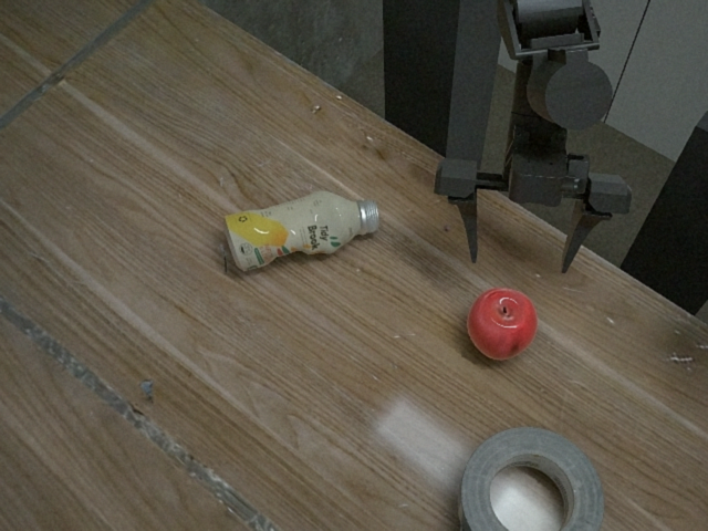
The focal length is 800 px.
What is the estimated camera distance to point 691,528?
2.563 feet

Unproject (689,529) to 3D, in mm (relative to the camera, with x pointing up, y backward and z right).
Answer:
(-257, -781, 327)

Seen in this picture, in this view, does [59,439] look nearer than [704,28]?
Yes

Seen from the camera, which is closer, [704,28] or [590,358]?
[590,358]

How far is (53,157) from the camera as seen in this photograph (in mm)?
1024

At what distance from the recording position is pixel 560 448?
0.773 m

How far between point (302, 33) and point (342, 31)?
16.5cm

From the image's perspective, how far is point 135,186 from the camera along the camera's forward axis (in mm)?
998

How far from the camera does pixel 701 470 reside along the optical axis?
806mm

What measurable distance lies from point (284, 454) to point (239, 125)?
43.3 cm

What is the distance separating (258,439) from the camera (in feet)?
2.763

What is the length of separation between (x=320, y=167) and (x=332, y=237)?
131 millimetres

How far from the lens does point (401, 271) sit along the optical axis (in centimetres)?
92.5

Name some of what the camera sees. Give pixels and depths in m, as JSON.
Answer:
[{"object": "gray duct tape roll", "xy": [485, 467], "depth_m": 0.768}, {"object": "red apple", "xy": [490, 318], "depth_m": 0.816}]

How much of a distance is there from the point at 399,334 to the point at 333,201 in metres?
0.166

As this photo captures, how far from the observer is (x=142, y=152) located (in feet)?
3.351

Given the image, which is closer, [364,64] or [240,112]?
[240,112]

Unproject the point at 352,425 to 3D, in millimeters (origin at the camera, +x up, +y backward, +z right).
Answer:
(-168, -845, -2)
